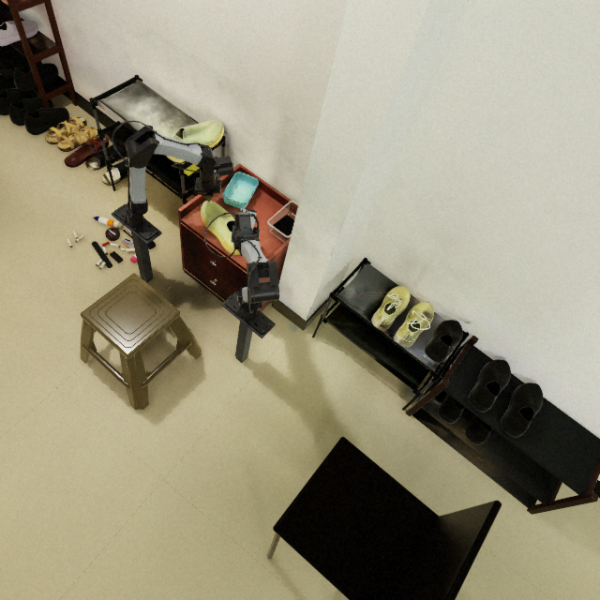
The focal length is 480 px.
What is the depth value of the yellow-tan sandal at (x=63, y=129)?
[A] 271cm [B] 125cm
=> [A]
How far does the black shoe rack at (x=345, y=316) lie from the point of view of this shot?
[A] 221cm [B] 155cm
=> [A]
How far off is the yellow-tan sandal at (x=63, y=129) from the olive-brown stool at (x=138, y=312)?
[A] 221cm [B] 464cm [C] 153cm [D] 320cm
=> [C]
